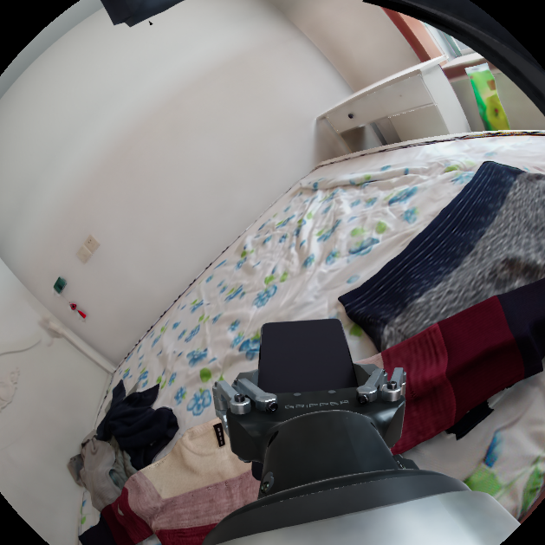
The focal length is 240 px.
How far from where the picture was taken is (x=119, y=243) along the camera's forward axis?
1.241 metres

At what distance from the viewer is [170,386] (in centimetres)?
66.5

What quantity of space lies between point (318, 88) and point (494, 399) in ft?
6.675

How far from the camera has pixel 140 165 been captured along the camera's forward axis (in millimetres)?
1181

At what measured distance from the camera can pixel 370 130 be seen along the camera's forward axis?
1.536 meters

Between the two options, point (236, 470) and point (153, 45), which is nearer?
point (236, 470)

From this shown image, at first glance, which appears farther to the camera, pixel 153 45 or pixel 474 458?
pixel 153 45

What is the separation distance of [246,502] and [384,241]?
60.8 cm

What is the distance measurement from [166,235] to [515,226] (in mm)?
1538

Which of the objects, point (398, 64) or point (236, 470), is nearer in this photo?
point (236, 470)

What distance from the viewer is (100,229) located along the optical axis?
1172 millimetres

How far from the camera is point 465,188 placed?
38.5 cm

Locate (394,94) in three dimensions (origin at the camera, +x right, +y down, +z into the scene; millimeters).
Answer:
(622, -928, 873)

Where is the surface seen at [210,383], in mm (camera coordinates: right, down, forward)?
(-168, 295, 572)

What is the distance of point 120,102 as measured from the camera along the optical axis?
1.008 metres

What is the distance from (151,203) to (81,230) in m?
0.492

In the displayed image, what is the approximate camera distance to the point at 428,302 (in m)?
0.316

